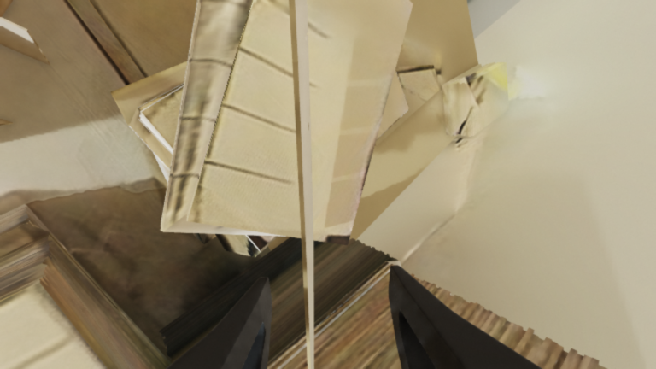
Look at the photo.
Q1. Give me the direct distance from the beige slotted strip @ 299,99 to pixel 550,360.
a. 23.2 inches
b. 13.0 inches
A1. b. 13.0 inches

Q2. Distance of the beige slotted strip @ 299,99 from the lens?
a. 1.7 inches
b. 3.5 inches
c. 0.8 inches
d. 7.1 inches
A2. b. 3.5 inches

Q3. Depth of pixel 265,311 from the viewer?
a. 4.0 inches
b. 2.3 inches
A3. a. 4.0 inches

